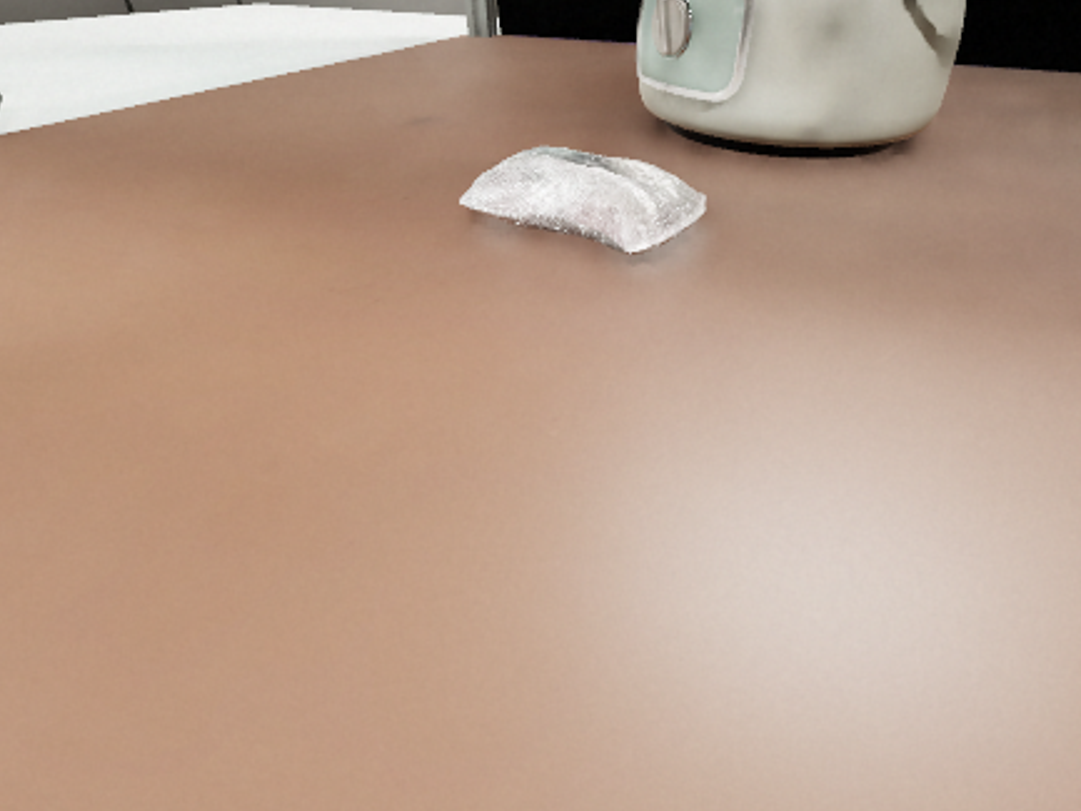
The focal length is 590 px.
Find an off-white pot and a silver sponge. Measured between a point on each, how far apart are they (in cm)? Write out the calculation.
Off-white pot: at (810, 73), depth: about 39.6 cm
Silver sponge: at (525, 180), depth: about 31.0 cm
Gap in the image plane: about 20.2 cm
Depth gap = 39.6 - 31.0 = 8.6 cm
Total distance = sqrt(gap in the image plane^2 + depth gap^2) = sqrt(20.2^2 + 8.6^2) = 22.0 cm
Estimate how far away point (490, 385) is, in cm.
20.8
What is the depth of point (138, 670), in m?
0.124
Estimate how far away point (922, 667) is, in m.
0.129
